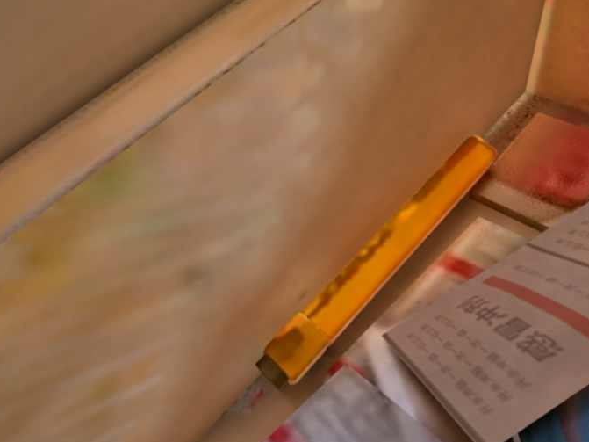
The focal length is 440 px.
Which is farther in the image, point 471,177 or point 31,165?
point 471,177

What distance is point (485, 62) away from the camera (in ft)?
0.578

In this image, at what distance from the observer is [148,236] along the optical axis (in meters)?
0.100

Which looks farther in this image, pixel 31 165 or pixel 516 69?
pixel 516 69

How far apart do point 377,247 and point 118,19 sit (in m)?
0.108

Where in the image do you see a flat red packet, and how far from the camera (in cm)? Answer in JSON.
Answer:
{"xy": [535, 184], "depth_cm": 18.2}

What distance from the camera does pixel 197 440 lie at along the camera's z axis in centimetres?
15.9

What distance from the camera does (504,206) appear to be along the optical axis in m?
0.180

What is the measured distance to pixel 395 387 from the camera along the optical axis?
0.151m

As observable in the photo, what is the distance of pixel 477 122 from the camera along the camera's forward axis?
7.86 inches

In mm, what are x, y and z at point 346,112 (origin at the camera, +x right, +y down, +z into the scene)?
(15, -31, 128)

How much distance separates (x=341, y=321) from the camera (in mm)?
150

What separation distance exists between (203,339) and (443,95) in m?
0.122

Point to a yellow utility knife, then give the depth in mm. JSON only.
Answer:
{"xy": [423, 213], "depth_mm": 167}

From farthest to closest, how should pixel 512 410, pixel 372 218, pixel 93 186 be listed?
pixel 372 218
pixel 512 410
pixel 93 186

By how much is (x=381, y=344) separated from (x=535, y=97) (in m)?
0.152

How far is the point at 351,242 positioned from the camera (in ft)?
0.554

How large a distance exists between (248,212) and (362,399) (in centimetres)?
7.9

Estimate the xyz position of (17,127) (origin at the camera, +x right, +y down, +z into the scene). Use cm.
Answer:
(-5.6, -1.9, 9.2)
